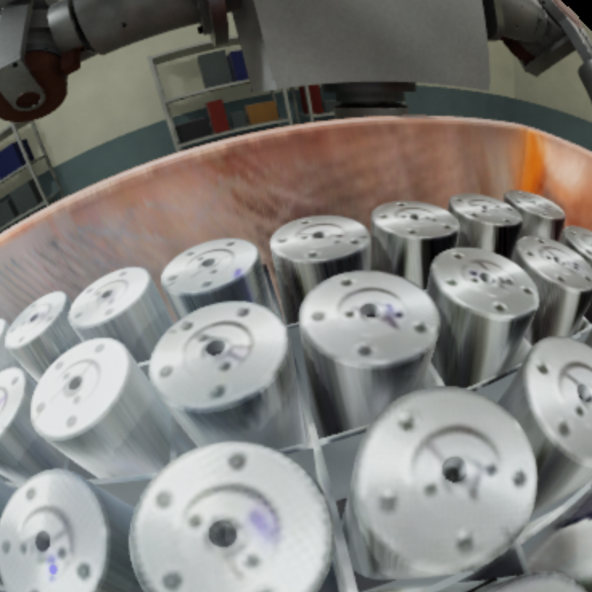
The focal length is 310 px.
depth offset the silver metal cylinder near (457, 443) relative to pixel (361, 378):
-2 centimeters
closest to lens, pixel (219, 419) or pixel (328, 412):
pixel (219, 419)
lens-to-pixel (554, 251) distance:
10 centimeters
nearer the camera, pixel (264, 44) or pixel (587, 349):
pixel (587, 349)
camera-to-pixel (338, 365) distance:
7 centimeters
